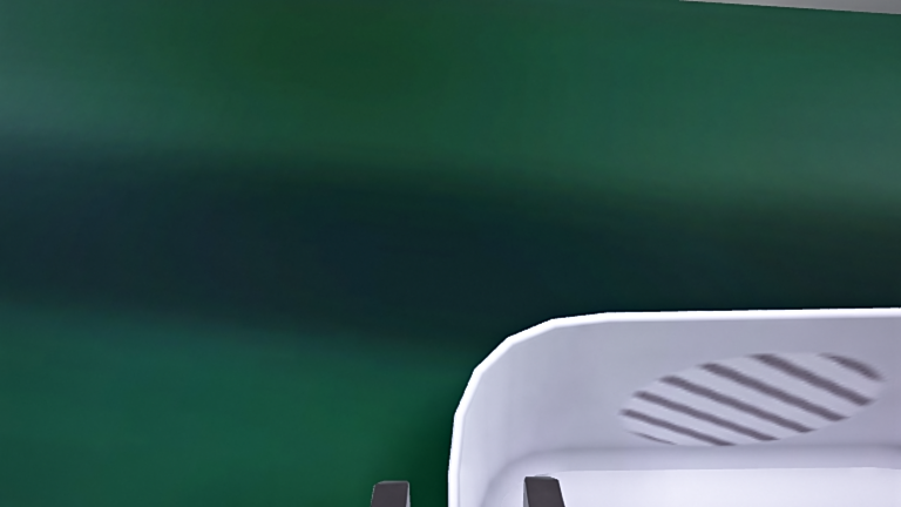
Operator: Is the surface at 83,379 on the gripper's right or left side?
Robot: Left.
Operator: Is the surface at 697,397 on the gripper's right or left side?
Robot: Right.
Operator: Is the surface at 176,249 on the gripper's right or left side?
Robot: Left.
